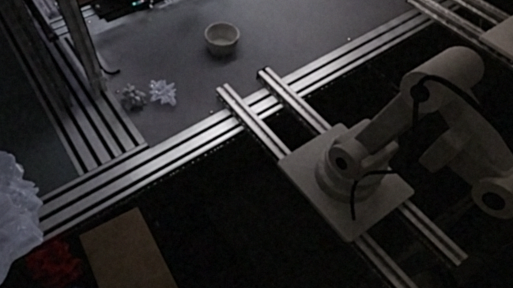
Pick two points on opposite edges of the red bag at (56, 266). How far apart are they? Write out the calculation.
Real size ~ 8.5 cm
Edge pixels: (38, 250), (75, 283)
Apparent size = sqrt((75 - 38)**2 + (283 - 250)**2) = 50 px
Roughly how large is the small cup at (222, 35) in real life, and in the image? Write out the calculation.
Real size ~ 8.9 cm
Edge pixels: (222, 22), (222, 56)
Apparent size = 56 - 22 = 34 px
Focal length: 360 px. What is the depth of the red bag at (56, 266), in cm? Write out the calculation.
Distance = focal length * real size / apparent size = 360 * 8.5 / 50 = 61.2 cm
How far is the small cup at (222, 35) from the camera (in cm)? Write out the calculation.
Distance = focal length * real size / apparent size = 360 * 8.9 / 34 = 94.2 cm
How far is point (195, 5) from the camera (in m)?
1.007
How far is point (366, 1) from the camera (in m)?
1.012
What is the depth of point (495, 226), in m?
1.440
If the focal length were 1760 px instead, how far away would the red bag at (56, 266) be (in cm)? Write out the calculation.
Distance = focal length * real size / apparent size = 1760 * 8.5 / 50 = 299.2 cm
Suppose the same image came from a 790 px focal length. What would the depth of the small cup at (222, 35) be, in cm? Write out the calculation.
Distance = focal length * real size / apparent size = 790 * 8.9 / 34 = 206.8 cm
